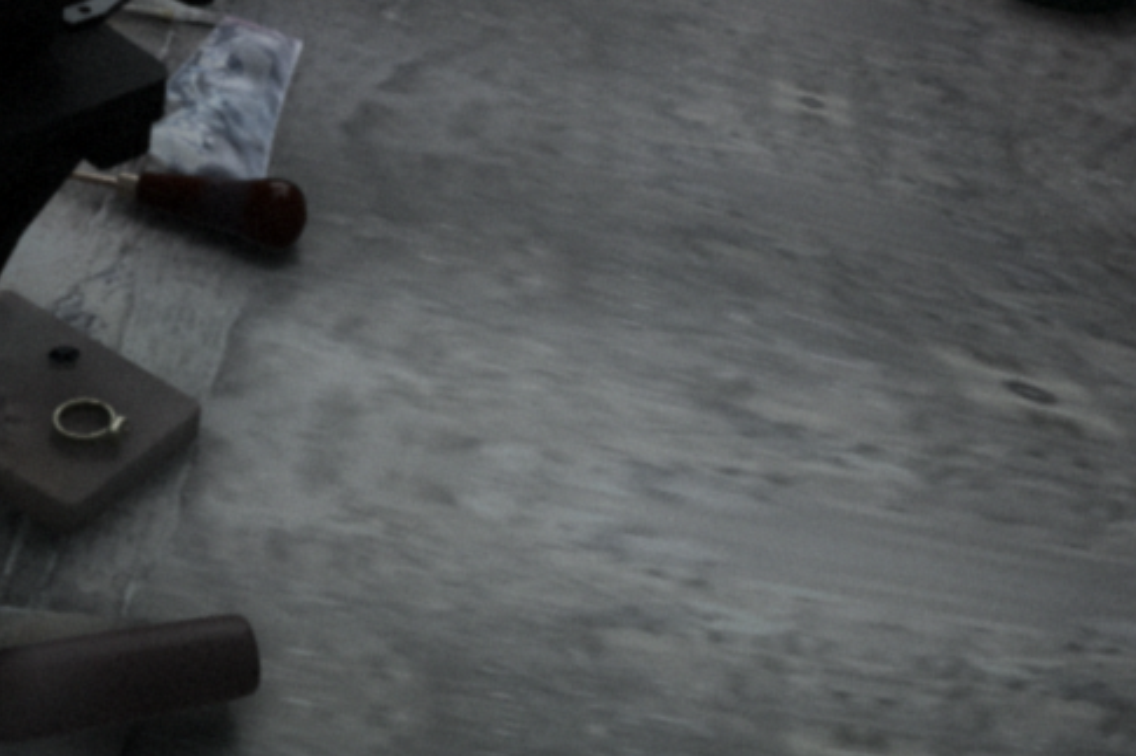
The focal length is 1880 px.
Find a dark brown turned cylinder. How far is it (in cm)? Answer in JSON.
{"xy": [129, 679], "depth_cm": 46.5}
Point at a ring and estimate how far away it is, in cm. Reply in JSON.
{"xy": [104, 436], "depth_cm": 53.6}
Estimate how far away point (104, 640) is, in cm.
46.8
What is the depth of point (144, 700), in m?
0.468
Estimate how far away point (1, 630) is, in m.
0.491
